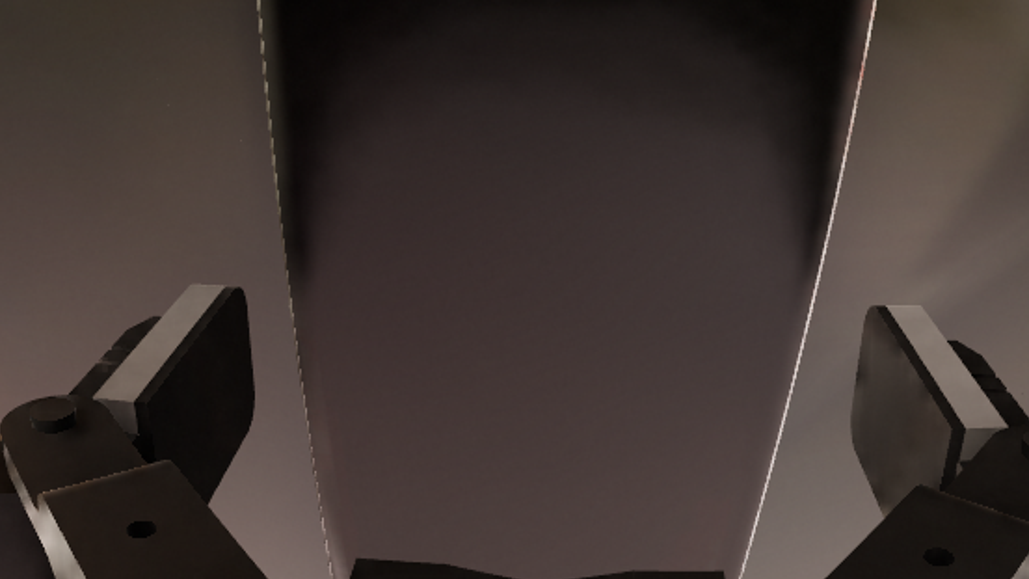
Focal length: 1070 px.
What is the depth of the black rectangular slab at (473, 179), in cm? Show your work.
Actual span ≈ 7.7 cm
Endpoints: (273, 173), (838, 192)
Span in the image = √((838 - 273)² + (192 - 173)²) = 565 px
Depth = focal length × actual span / span in the image = 1070 × 7.7 / 565 = 14.6 cm
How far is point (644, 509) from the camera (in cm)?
17.6
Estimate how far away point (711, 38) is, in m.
0.13
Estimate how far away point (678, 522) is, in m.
0.18
